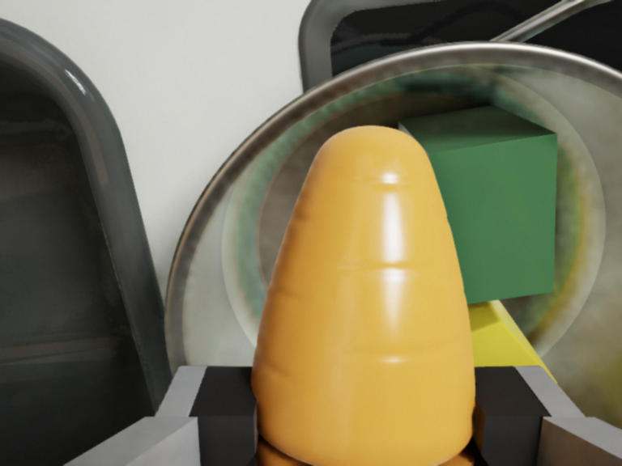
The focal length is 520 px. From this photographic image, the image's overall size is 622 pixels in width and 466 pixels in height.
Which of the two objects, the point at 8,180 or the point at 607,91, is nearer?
the point at 607,91

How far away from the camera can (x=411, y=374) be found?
0.069 metres

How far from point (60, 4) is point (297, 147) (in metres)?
0.071

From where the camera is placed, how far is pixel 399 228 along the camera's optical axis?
0.231 ft

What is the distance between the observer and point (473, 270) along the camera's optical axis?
11.7cm

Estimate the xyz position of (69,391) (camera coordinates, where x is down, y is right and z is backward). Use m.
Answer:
(0.072, -0.111, -0.237)

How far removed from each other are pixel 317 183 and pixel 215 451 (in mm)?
42

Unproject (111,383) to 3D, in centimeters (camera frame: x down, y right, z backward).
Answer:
(6.9, -9.2, -23.8)

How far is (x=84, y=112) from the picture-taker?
0.459 ft

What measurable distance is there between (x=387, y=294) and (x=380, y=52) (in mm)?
88

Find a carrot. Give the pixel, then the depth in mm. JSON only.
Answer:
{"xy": [378, 307], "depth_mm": 69}

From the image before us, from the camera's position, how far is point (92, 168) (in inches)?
5.75

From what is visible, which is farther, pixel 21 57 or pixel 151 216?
pixel 151 216

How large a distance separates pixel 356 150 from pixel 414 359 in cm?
3.0

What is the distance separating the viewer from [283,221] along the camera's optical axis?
0.505 ft

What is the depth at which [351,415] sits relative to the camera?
2.71 inches

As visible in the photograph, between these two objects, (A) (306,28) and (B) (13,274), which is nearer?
(A) (306,28)

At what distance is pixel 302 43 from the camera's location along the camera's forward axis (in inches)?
5.36
